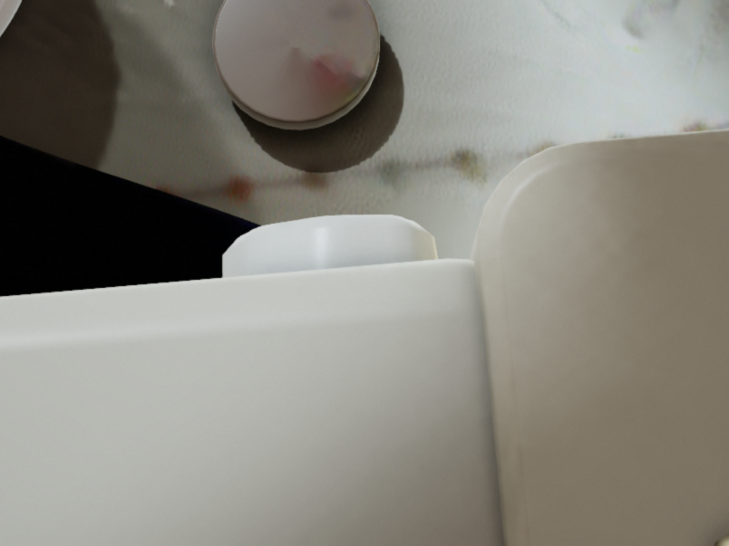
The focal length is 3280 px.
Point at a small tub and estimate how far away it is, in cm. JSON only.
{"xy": [285, 67], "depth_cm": 91.6}
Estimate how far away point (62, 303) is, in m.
0.630
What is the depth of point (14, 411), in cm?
62.4
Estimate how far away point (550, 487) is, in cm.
62.0
